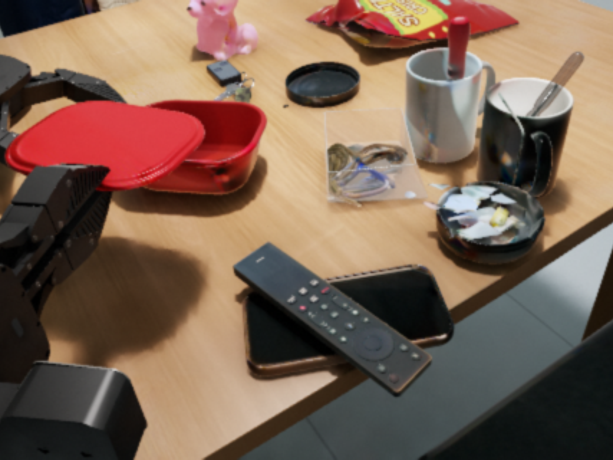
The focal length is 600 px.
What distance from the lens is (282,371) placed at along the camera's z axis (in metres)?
0.46

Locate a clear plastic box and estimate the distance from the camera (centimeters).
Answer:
[342, 122], 67.7 centimeters

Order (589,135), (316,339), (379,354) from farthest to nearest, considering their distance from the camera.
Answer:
(589,135) → (316,339) → (379,354)

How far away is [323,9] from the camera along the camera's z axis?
3.176 feet

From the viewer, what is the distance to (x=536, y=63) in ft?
2.64

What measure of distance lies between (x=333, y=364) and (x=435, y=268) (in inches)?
5.39

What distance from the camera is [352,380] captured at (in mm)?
468

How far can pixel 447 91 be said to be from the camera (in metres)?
0.59

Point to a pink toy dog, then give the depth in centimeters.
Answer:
(231,40), 88.2 centimeters

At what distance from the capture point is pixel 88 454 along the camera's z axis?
0.26 m

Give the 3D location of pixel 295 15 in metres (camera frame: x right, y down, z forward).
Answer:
(-0.019, -0.356, 1.001)

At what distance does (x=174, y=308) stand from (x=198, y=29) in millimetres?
525

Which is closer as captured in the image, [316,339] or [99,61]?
[316,339]

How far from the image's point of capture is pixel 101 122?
503 millimetres

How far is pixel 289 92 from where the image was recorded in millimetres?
776

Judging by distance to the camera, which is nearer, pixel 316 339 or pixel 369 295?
pixel 316 339

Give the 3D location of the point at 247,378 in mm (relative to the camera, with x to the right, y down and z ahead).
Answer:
(-45, 114, 461)

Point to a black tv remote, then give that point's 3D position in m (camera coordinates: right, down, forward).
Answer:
(392, 362), at (0.062, 0.095, 0.432)

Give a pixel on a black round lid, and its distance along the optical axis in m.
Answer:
(345, 84), 0.800 m

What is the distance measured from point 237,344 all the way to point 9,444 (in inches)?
9.38

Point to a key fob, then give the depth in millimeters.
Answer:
(217,71), 840 millimeters

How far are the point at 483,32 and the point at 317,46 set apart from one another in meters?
0.24
